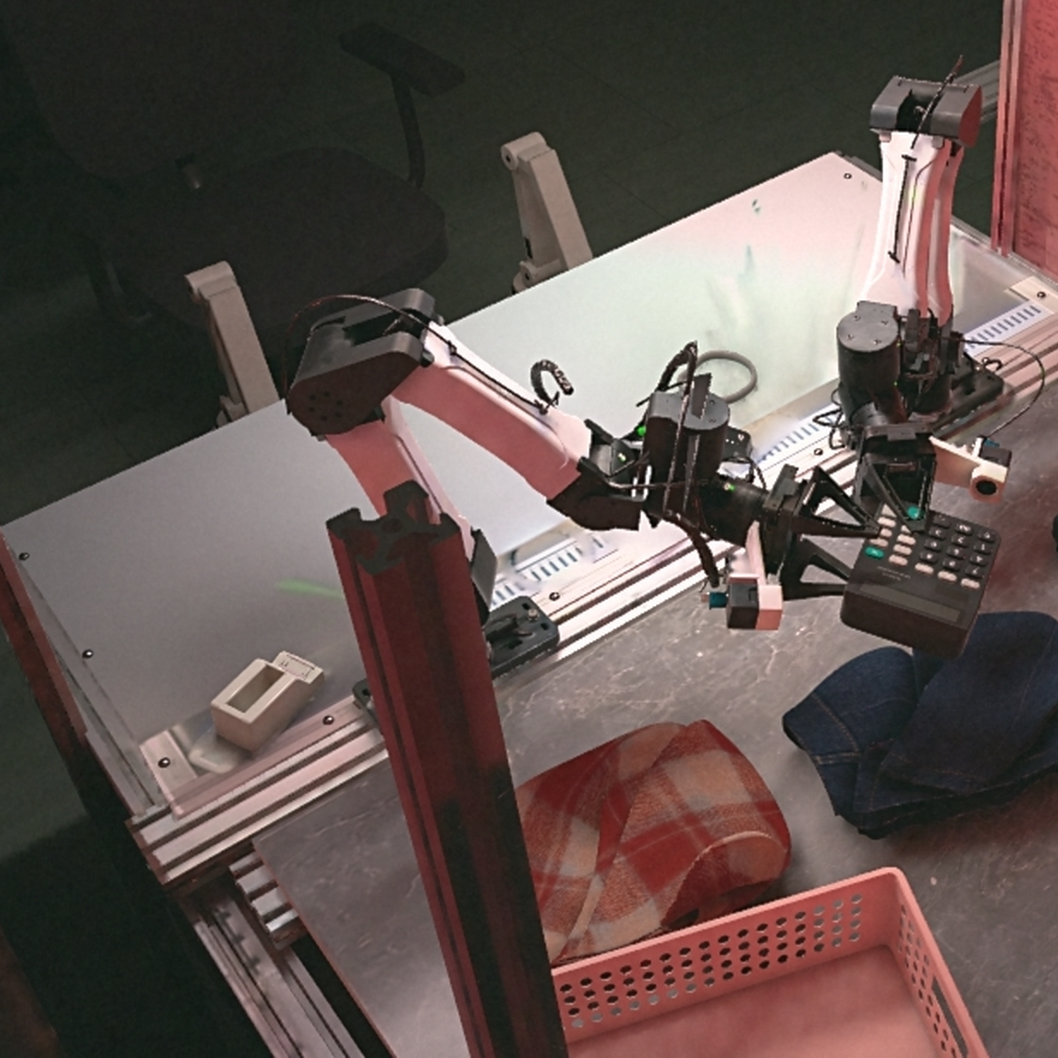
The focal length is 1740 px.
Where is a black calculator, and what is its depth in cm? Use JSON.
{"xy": [918, 588], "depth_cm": 151.7}
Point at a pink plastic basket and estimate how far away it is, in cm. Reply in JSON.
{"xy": [816, 995], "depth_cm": 143.6}
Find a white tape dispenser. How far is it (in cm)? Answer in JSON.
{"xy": [280, 682], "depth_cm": 166.8}
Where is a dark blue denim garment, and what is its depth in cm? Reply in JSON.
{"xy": [952, 763], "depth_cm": 155.7}
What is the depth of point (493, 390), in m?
1.484
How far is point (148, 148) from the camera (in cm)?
286.5
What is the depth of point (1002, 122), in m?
2.155
